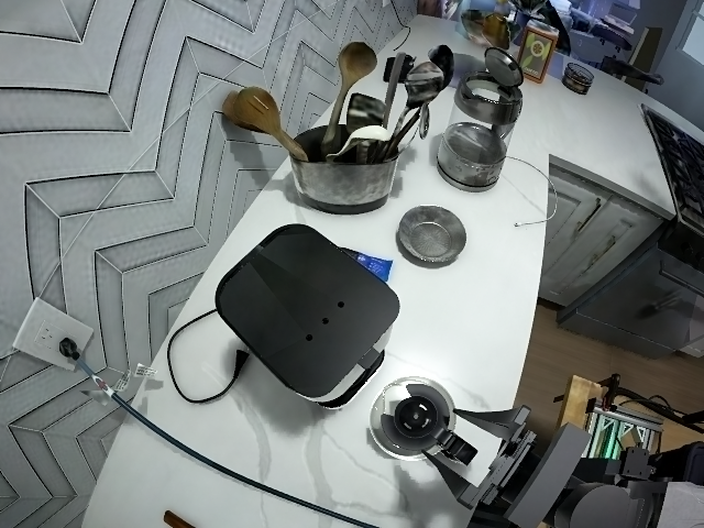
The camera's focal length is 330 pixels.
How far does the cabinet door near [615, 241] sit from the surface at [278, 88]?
1136 millimeters
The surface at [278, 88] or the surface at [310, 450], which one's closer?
That's the surface at [310, 450].
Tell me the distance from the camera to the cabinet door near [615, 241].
871 millimeters, roughly.
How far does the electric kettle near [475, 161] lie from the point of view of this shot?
About 616 millimeters.
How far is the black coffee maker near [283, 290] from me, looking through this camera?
Roughly 319 millimeters.
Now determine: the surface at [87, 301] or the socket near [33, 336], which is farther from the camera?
It's the surface at [87, 301].
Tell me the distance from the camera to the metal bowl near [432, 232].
645 millimeters.
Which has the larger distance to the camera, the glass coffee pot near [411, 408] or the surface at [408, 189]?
The farther one is the surface at [408, 189].
